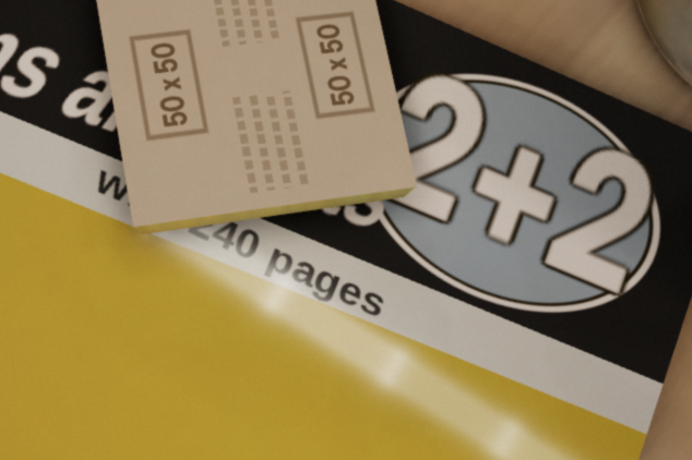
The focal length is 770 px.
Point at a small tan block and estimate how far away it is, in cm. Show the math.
Position in the image: (229, 77)
Endpoints: (112, 99), (388, 60)
Apparent span = √((388 − 112)² + (99 − 60)²) = 279 px
Actual span ≈ 5.0 cm
Distance = focal length × actual span / apparent span = 770 × 5.0 / 279 = 13.8 cm
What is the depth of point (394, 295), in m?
0.15
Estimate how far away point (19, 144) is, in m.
0.14
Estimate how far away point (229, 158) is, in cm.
13.4
